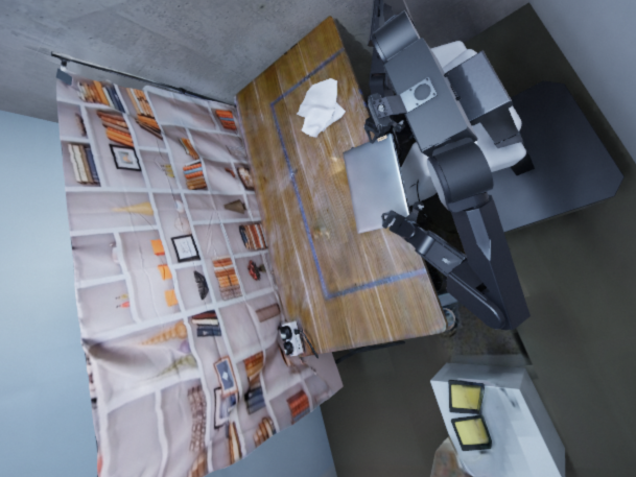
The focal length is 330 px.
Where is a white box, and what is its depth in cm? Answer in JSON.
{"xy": [509, 430], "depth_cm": 148.7}
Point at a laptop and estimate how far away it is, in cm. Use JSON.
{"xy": [369, 183], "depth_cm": 138.2}
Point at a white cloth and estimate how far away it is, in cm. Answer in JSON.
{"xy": [325, 113], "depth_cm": 153.1}
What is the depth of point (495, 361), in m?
1.81
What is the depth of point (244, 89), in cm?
196.3
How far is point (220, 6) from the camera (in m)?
1.45
